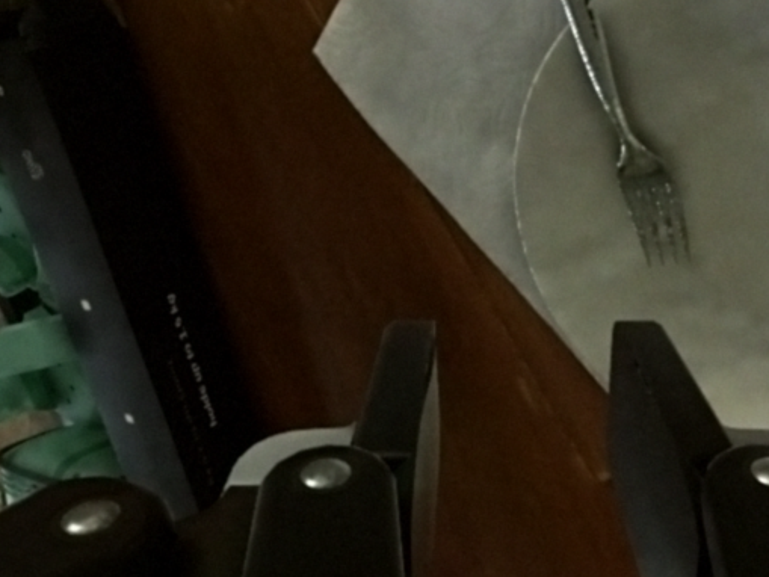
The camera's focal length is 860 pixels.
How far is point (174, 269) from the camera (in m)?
0.577
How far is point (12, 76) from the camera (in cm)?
51.1
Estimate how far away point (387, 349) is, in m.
0.106
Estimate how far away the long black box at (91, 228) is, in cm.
56.8
